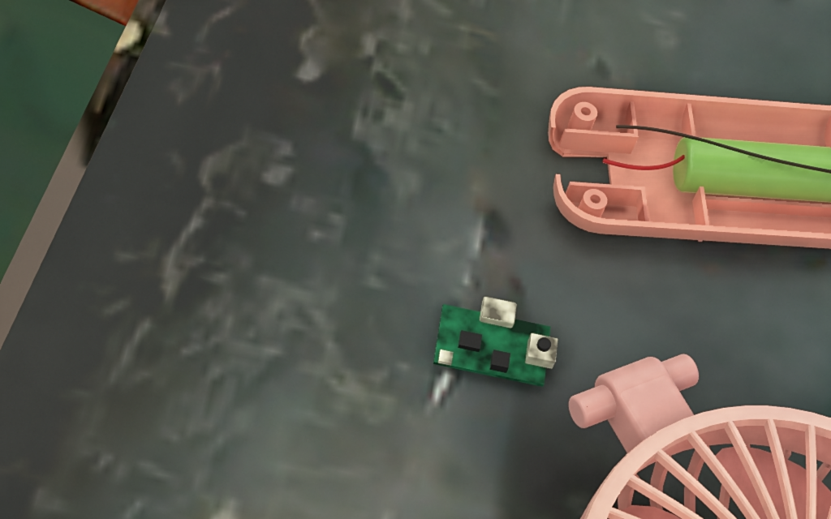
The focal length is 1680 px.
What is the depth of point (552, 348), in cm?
38.7
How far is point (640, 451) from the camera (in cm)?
33.4
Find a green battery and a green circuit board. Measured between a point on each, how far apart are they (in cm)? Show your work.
Green battery: at (812, 173), depth ≈ 41.8 cm
Green circuit board: at (486, 334), depth ≈ 39.1 cm
Offset across the image ≈ 9.1 cm
Depth offset = 41.8 − 39.1 = 2.7 cm
Distance = √(offset across the image² + depth offset²) = √(9.1² + 2.7²) = 9.5 cm
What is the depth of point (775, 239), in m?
0.412
